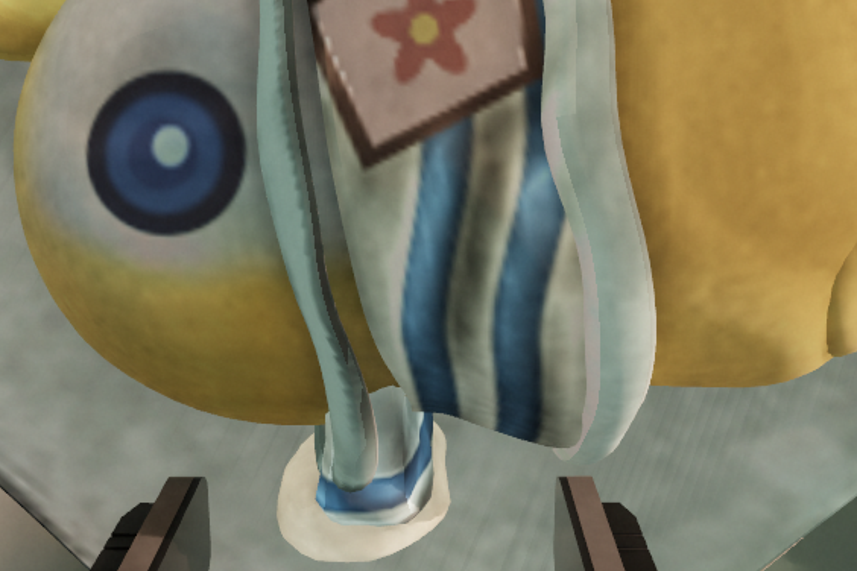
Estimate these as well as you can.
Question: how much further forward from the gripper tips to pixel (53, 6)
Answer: About 1.2 cm

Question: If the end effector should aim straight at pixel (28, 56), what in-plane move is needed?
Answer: 6.7 cm left, 9.2 cm up

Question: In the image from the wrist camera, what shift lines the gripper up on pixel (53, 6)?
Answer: 6.3 cm left, 10.1 cm up

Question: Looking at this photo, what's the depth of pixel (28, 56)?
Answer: About 17.6 cm

